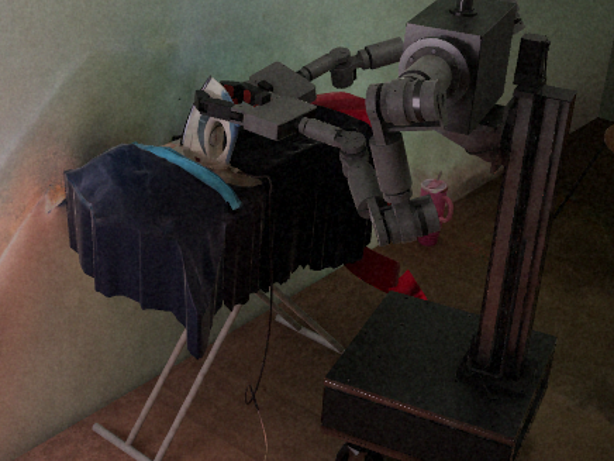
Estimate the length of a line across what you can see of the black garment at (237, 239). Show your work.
True size ≈ 33.8 cm
Opposite edges: (232, 309), (242, 186)
Size in pixels = sqrt((242 - 232)^2 + (309 - 186)^2) = 123 px
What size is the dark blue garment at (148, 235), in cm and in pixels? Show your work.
True size ≈ 49.6 cm
Opposite edges: (65, 178), (222, 285)
Size in pixels = sqrt((222 - 65)^2 + (285 - 178)^2) = 190 px
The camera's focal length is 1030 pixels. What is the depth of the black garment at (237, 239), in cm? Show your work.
Depth = focal length * true size / size in pixels = 1030 * 33.8 / 123 = 283.0 cm
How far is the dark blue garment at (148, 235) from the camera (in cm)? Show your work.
Depth = focal length * true size / size in pixels = 1030 * 49.6 / 190 = 268.9 cm
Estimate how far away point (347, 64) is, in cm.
301.9
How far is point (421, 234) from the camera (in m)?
2.333
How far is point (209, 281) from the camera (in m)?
2.586
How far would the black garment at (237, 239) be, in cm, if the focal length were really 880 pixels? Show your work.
Depth = focal length * true size / size in pixels = 880 * 33.8 / 123 = 241.8 cm
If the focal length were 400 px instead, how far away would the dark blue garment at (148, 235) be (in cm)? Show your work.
Depth = focal length * true size / size in pixels = 400 * 49.6 / 190 = 104.4 cm
